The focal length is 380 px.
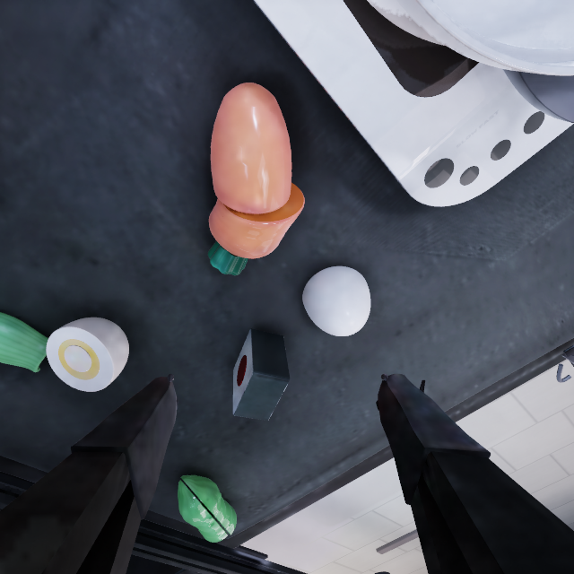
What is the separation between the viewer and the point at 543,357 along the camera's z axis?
27.3cm

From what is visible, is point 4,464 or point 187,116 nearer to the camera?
point 187,116

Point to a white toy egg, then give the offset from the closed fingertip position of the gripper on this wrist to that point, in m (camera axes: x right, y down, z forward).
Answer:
(347, 307), offset (0.034, -0.017, 0.083)

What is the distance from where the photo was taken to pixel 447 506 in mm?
72

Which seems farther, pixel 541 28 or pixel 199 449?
pixel 199 449

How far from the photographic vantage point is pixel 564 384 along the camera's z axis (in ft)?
5.091

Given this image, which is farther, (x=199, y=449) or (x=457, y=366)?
(x=199, y=449)

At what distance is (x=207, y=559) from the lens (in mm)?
357

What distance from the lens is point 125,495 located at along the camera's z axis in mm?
87

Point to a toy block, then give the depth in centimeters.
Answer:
(271, 368), 20.3 centimeters

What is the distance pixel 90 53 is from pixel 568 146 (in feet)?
0.716

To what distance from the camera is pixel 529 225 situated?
20.8 centimetres

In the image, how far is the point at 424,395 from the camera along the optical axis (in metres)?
0.094

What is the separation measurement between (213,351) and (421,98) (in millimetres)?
173

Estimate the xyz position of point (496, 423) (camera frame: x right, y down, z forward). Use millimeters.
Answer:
(920, 601, 1655)

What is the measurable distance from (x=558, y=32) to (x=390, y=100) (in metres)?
0.048

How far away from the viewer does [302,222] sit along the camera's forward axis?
19.2 centimetres

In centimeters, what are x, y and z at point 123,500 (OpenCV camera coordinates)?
(-3.8, 4.9, 8.7)

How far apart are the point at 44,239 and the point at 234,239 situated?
9.8cm

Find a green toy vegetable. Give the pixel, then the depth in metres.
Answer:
(227,514), 0.306 metres

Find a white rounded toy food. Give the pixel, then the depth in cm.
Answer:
(87, 358), 18.8 cm
